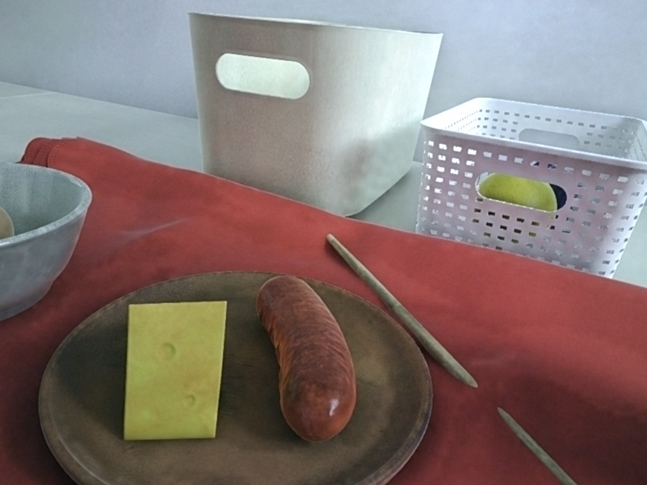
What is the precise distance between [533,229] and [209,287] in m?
0.207

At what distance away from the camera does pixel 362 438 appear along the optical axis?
18.5 centimetres

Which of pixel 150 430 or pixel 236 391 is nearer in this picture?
pixel 150 430

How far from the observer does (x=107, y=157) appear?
428 millimetres

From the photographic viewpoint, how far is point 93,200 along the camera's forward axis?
391 millimetres

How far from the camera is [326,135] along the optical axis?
0.373m

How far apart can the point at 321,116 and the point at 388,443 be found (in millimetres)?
248

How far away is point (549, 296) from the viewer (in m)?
0.290

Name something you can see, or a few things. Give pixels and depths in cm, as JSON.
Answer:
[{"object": "yellow cheese wedge", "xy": [167, 370], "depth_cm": 17.2}, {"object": "cream bin", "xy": [296, 142], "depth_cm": 38.1}, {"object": "wooden chopstick", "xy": [433, 347], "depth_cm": 24.1}, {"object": "sausage", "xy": [324, 376], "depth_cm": 17.5}, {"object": "white plastic basket", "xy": [619, 191], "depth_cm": 43.2}]

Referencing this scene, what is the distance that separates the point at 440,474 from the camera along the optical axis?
0.572 ft

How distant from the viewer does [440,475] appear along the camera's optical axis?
0.570 ft

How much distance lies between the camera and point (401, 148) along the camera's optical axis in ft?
1.555

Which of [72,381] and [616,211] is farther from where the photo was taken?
[616,211]

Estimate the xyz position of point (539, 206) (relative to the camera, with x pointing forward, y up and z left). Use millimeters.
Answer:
(353, 25, -148)

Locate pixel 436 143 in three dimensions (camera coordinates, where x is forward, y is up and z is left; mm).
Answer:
(339, 65, -75)

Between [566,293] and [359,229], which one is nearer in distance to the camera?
[566,293]

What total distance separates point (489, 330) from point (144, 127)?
1.760ft

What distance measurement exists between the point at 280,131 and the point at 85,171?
17.1 centimetres
